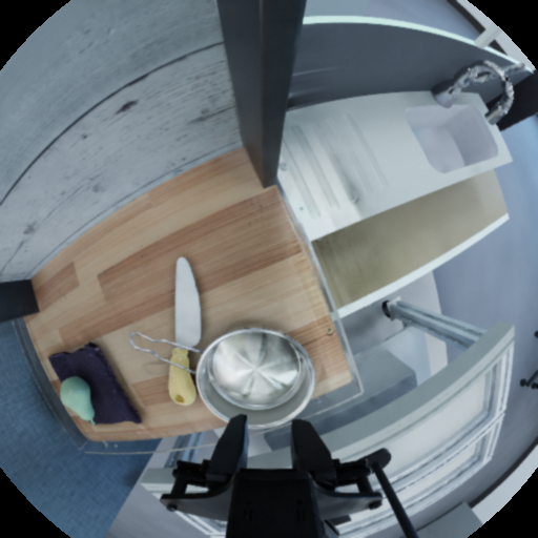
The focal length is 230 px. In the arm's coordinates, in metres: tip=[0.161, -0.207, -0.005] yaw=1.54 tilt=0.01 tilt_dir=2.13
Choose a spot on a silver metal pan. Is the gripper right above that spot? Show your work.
Silver metal pan: at (256, 379)
Going straight down, the gripper lands at: (269, 378)
Gap right in the picture ≈ -0.012 m
Gap up in the picture ≈ -0.001 m
Picture right, in the arm's axes = (cos(yaw), sin(yaw)) = (cos(1.54), sin(1.54)) = (0.031, 1.000)
Picture up, in the arm's axes = (-sin(yaw), cos(yaw)) = (-1.000, 0.031)
Move = gap right × picture right + gap up × picture up = -0.012 × (0.031, 1.000) + (-0.001) × (-1.000, 0.031) = (0.001, -0.012) m
Target = tip + move = (0.161, -0.207) + (0.001, -0.012) = (0.162, -0.219) m
Distance to move = √(0.001² + (-0.012)²) = 0.012 m
Lined up (within 0.02 m)? 0.012 < 0.02, so yes
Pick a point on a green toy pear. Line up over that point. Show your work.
Green toy pear: at (77, 392)
Going straight down, the gripper lands at: (269, 378)
Gap right in the picture ≈ -0.202 m
Gap up in the picture ≈ -0.027 m
Picture right, in the arm's axes = (cos(yaw), sin(yaw)) = (cos(1.54), sin(1.54)) = (0.031, 1.000)
Picture up, in the arm's axes = (-sin(yaw), cos(yaw)) = (-1.000, 0.031)
Move = gap right × picture right + gap up × picture up = -0.202 × (0.031, 1.000) + (-0.027) × (-1.000, 0.031) = (0.021, -0.203) m
Target = tip + move = (0.161, -0.207) + (0.021, -0.203) = (0.182, -0.410) m
Distance to move = √(0.021² + (-0.203)²) = 0.204 m
Lined up before the move (within 0.02 m)? 0.204 ≥ 0.02, so no
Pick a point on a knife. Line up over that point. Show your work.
Knife: at (188, 326)
Going straight down, the gripper lands at: (269, 378)
Gap right in the picture ≈ -0.070 m
Gap up in the picture ≈ 0.052 m
Picture right, in the arm's axes = (cos(yaw), sin(yaw)) = (cos(1.54), sin(1.54)) = (0.031, 1.000)
Picture up, in the arm's axes = (-sin(yaw), cos(yaw)) = (-1.000, 0.031)
Move = gap right × picture right + gap up × picture up = -0.070 × (0.031, 1.000) + 0.052 × (-1.000, 0.031) = (-0.054, -0.068) m
Target = tip + move = (0.161, -0.207) + (-0.054, -0.068) = (0.107, -0.275) m
Distance to move = √((-0.054)² + (-0.068)²) = 0.087 m
Lined up before the move (within 0.02 m)? 0.087 ≥ 0.02, so no
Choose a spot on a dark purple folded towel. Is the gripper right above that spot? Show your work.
Dark purple folded towel: at (110, 405)
Going straight down, the gripper lands at: (269, 378)
Gap right in the picture ≈ -0.181 m
Gap up in the picture ≈ -0.055 m
Picture right, in the arm's axes = (cos(yaw), sin(yaw)) = (cos(1.54), sin(1.54)) = (0.031, 1.000)
Picture up, in the arm's axes = (-sin(yaw), cos(yaw)) = (-1.000, 0.031)
Move = gap right × picture right + gap up × picture up = -0.181 × (0.031, 1.000) + (-0.055) × (-1.000, 0.031) = (0.049, -0.183) m
Target = tip + move = (0.161, -0.207) + (0.049, -0.183) = (0.210, -0.390) m
Distance to move = √(0.049² + (-0.183)²) = 0.189 m
Lined up (within 0.02 m)? 0.189 ≥ 0.02, so no
